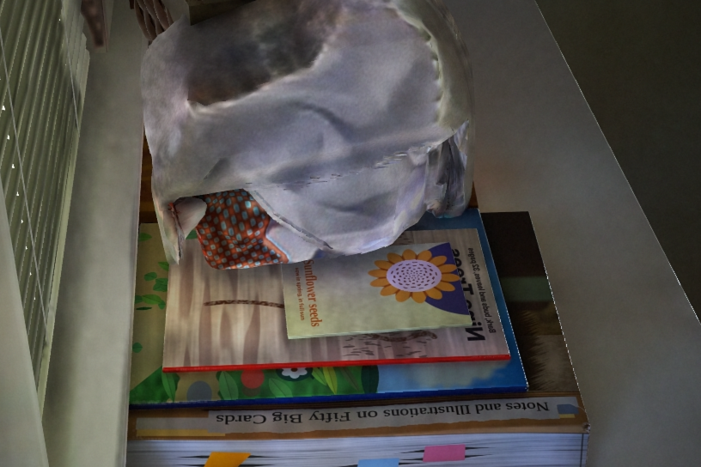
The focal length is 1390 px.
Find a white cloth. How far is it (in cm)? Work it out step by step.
Pixel: (368, 94)
Endpoints: (146, 135), (474, 121)
Size in pixels = sqrt((474 - 146)^2 + (135 - 121)^2) = 328 px
Actual size ≈ 23.2 cm
Depth = focal length * actual size / size in pixels = 1390 * 23.2 / 328 = 98.3 cm
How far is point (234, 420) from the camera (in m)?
0.867
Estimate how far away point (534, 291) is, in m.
0.969
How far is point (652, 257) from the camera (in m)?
1.087
